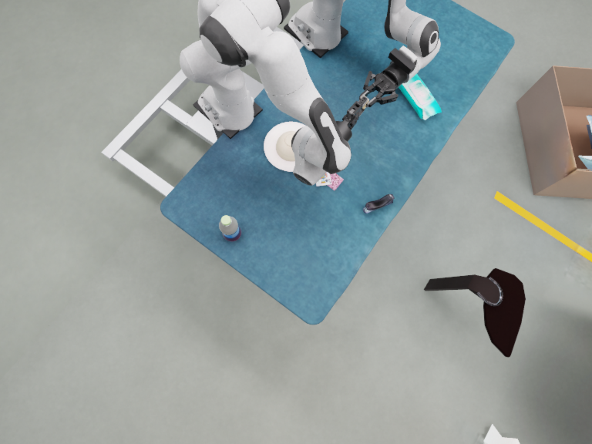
What's the depth of the soda bottle at [235, 230] in this frame?
Roughly 4.1 feet
What's the depth of the black stapler at [378, 203] in this frame?
Roughly 4.5 feet
What's the depth of the spot at [407, 325] in this frame?
Roughly 6.5 feet
What's the depth of the spot at [15, 357] in this frame?
Roughly 6.2 feet
What's the depth of the spot at [174, 171] in this frame?
Roughly 7.2 feet
What's the depth of the spot at [154, 332] in this frame?
Roughly 6.4 feet
